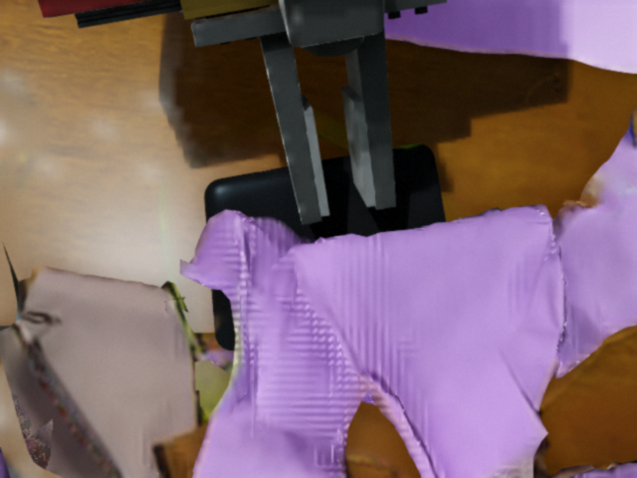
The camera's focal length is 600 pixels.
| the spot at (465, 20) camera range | 0.252 m |
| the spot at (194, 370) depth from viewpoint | 0.216 m |
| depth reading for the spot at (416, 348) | 0.197 m |
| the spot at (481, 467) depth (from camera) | 0.198 m |
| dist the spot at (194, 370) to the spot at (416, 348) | 0.080 m |
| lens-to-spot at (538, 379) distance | 0.203 m |
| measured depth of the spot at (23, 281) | 0.226 m |
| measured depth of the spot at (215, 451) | 0.202 m |
